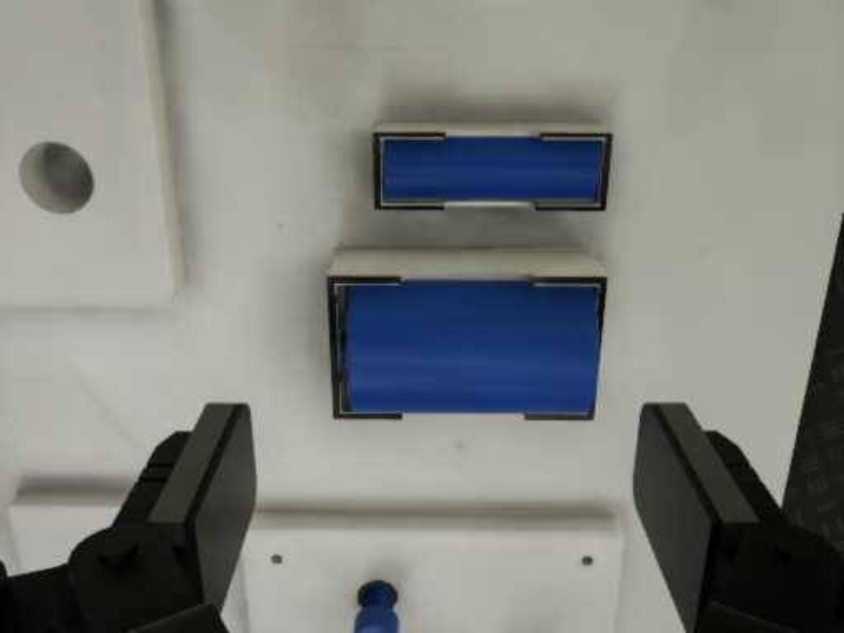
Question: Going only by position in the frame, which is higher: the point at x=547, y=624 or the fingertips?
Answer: the fingertips

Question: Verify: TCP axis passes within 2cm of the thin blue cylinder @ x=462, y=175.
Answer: no

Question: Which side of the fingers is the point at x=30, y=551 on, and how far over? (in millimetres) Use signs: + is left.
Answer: +118

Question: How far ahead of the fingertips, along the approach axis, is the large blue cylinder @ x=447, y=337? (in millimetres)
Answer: 41

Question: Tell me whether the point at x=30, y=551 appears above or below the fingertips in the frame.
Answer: below

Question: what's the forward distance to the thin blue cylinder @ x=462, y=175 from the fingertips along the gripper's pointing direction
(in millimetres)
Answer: 56

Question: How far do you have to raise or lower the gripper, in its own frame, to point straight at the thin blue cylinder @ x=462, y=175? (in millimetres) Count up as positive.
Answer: +37

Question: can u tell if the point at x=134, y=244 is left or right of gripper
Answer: left

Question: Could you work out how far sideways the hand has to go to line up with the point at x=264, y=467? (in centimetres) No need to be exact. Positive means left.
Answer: +5

